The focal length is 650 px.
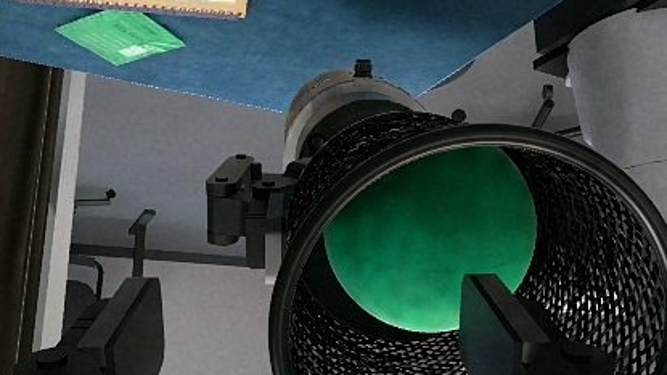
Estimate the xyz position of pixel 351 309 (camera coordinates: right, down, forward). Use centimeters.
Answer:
(0.6, 4.3, 23.0)

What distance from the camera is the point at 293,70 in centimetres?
70.7

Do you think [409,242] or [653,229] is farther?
[409,242]

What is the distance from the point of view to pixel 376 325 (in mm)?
232

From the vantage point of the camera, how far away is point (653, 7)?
0.587 m

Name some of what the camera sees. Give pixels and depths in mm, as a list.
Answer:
- green packet (135, 39): 625 mm

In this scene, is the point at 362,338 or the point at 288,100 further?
the point at 288,100

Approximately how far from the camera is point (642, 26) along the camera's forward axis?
23.39 inches

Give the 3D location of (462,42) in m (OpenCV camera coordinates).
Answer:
(0.127, -0.143, 0.657)

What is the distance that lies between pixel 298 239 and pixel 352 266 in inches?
1.95

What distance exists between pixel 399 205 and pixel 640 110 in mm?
496

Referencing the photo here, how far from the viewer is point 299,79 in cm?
72.9

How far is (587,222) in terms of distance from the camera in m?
0.172

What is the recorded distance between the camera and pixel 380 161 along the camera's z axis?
128 mm

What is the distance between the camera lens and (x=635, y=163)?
1.906 ft

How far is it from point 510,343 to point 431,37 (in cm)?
56.1

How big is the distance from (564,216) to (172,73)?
0.591 metres

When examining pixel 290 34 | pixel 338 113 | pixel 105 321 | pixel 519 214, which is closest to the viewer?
pixel 105 321
